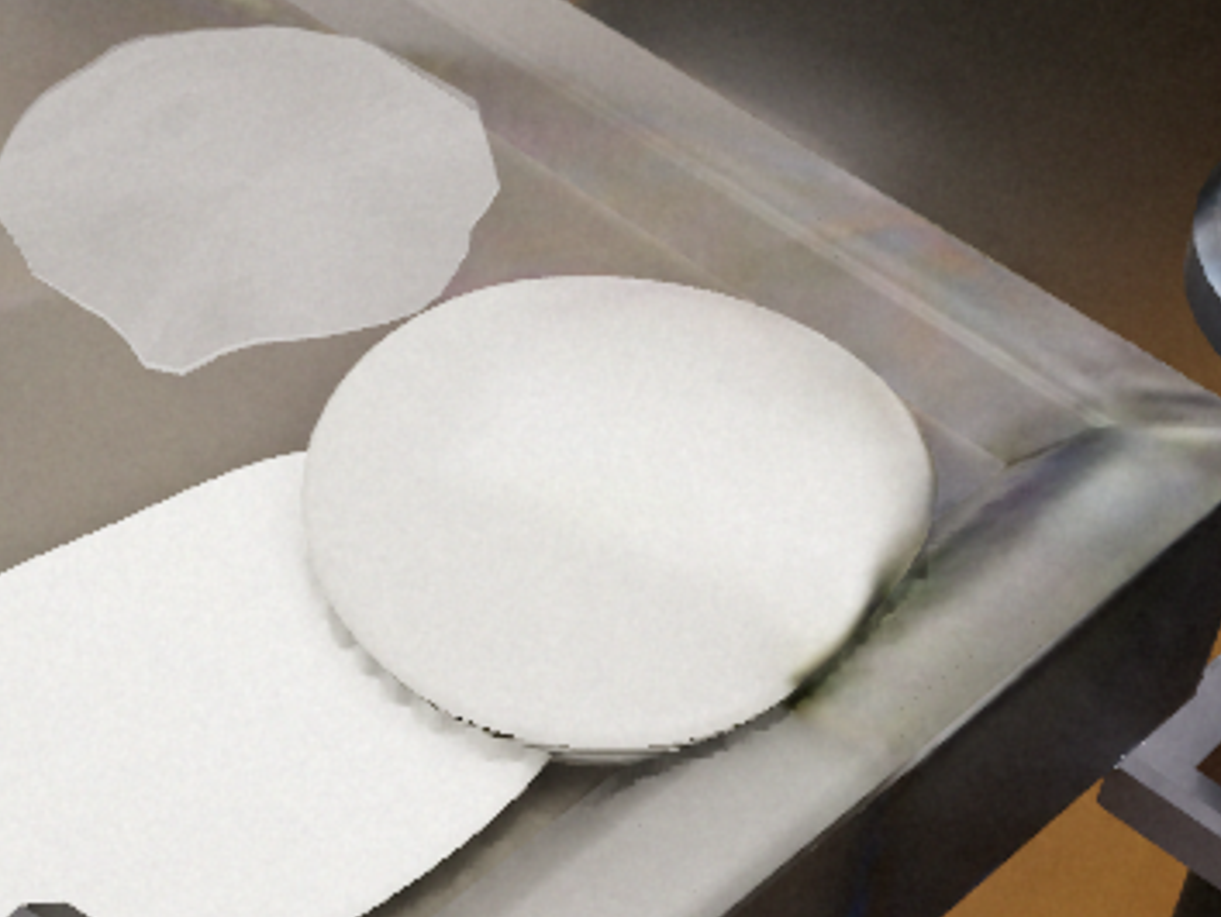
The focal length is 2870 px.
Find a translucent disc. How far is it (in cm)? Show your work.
Pixel: (222, 132)
Edges: (17, 241), (482, 125)
Apparent size = sqrt((482 - 17)^2 + (241 - 125)^2) = 479 px
True size: about 12.9 cm
Depth = focal length * true size / apparent size = 2870 * 12.9 / 479 = 77.3 cm
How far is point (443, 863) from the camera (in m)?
0.62
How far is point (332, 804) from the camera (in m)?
0.62
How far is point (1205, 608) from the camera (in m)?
0.72
